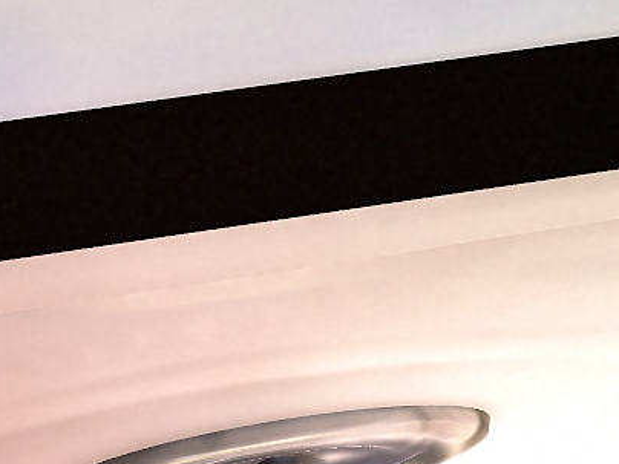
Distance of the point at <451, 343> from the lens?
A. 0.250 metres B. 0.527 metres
A. 0.250 metres
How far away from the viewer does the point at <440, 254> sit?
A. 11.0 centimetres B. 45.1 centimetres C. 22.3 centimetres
C. 22.3 centimetres
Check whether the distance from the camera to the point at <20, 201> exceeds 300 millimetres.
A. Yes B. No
A. Yes
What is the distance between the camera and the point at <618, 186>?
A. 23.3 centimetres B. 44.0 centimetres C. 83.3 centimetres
A. 23.3 centimetres
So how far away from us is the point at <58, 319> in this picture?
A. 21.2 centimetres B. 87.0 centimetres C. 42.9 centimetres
A. 21.2 centimetres
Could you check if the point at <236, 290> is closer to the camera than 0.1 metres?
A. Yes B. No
B. No
